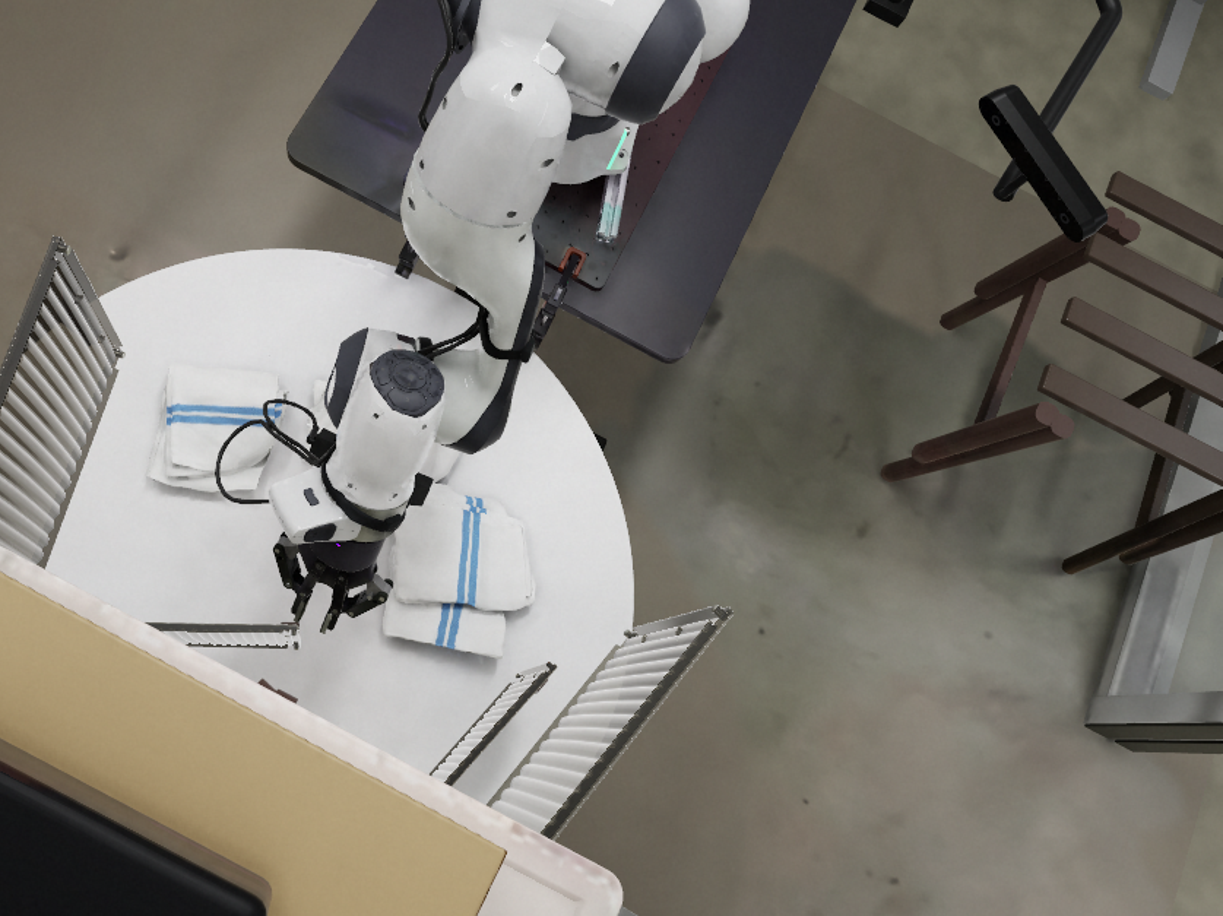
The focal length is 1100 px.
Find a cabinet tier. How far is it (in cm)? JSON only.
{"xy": [79, 354], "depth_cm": 77.0}
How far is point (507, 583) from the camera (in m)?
1.42
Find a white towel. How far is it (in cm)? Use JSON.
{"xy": [452, 551], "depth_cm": 140.7}
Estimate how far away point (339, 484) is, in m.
1.02
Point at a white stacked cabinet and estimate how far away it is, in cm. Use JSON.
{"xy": [478, 731], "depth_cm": 126.8}
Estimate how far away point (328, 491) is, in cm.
103.0
